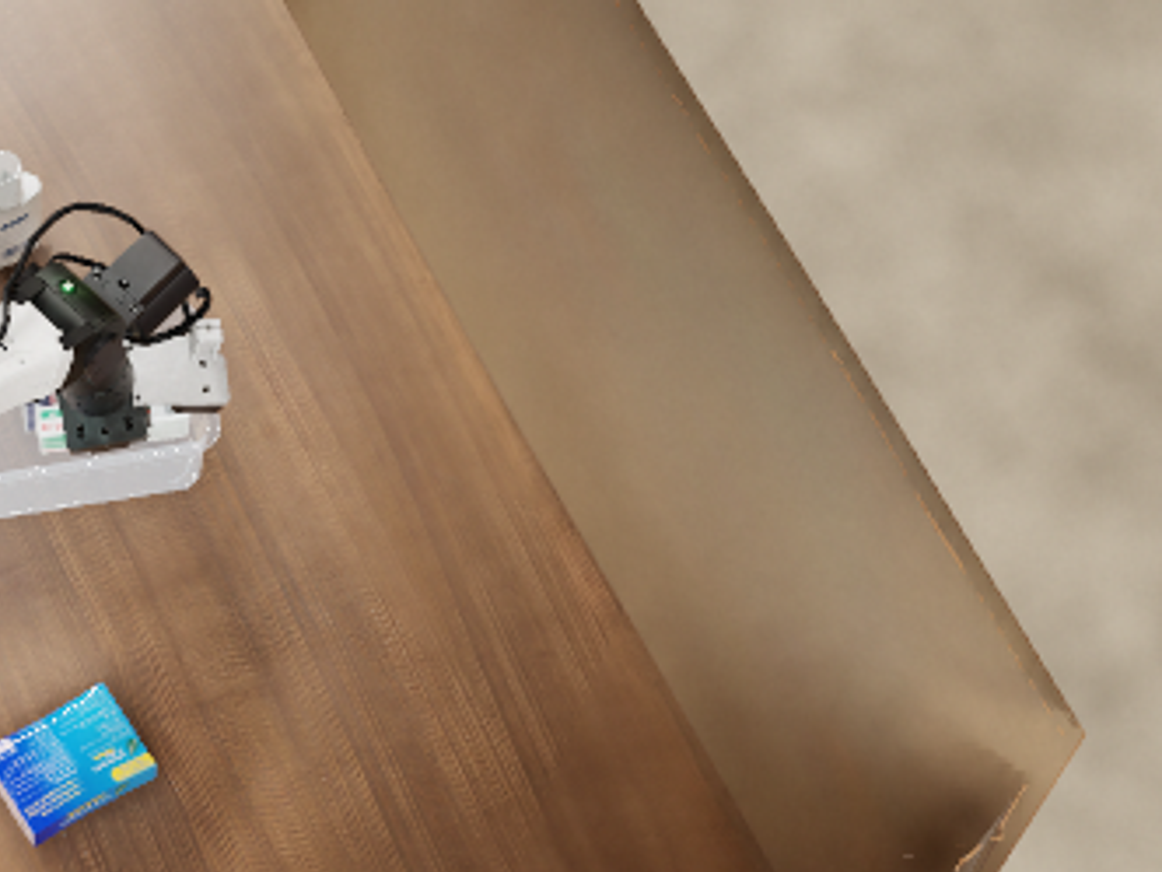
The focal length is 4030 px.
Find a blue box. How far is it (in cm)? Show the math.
Location: (71, 758)
Edges: (3, 801), (132, 727)
Apparent size = √((132 − 3)² + (801 − 727)²) = 149 px
True size ≈ 11.6 cm
Distance from the camera = focal length × true size / apparent size = 4030 × 11.6 / 149 = 313.7 cm
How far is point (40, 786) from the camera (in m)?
3.118
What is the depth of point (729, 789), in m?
3.163
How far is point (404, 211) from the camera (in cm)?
332.5
